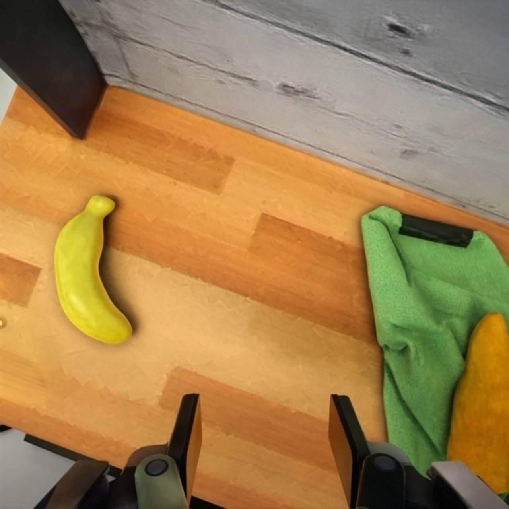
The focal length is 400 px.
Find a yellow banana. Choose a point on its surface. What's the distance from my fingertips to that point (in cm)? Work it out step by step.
Where the fingertips would meet: pixel (265, 413), depth: about 16.6 cm
Yellow banana: pixel (80, 300), depth: about 23.9 cm
Forward = object depth - fingertip depth = 23.9 - 16.6 = 7.3 cm
Right of the fingertips: about -11.0 cm
Down from the fingertips: about -3.9 cm
Total distance = sqrt(forward^2 + right^2 + down^2) = sqrt(7.3^2 + (-11.0)^2 + (-3.9)^2) = 13.8 cm
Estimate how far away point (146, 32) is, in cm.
20.6
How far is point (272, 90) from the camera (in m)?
0.218
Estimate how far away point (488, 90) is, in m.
0.156
